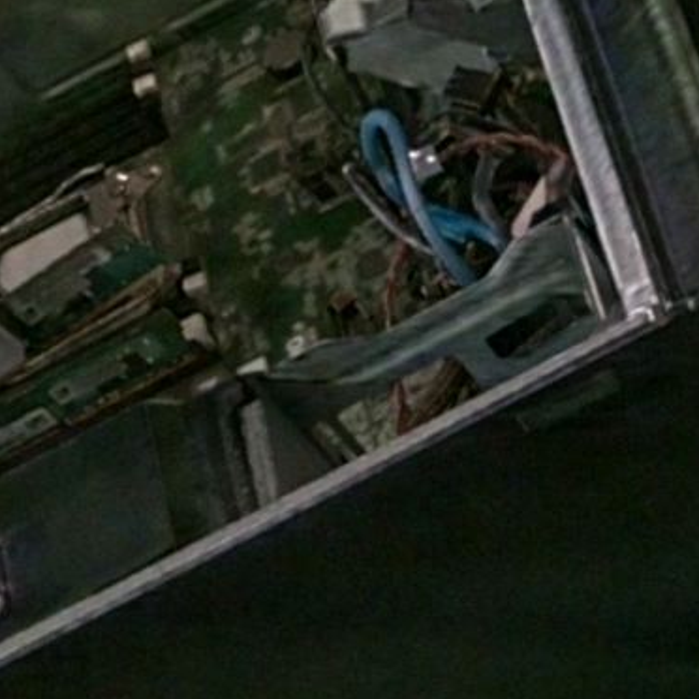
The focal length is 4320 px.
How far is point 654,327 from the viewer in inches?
49.40

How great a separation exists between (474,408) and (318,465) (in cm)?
10.7

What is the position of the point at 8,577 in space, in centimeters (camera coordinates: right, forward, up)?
(-10.5, 132.8, -7.0)

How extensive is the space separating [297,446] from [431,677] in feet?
0.27

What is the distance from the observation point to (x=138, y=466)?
132.9 centimetres

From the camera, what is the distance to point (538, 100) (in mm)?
1435

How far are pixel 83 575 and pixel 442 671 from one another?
118 millimetres

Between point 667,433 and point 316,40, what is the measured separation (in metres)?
0.39

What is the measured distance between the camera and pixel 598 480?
1.29m

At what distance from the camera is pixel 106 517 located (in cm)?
132.2

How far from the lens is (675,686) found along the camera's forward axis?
53.80 inches

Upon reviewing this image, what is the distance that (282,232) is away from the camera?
1.58 metres

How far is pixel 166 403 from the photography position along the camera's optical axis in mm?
1349

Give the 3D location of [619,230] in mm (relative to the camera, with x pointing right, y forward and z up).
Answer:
(80, 1283, 35)

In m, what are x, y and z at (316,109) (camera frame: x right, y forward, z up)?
(-0.012, 1.615, 0.090)

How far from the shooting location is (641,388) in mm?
1269
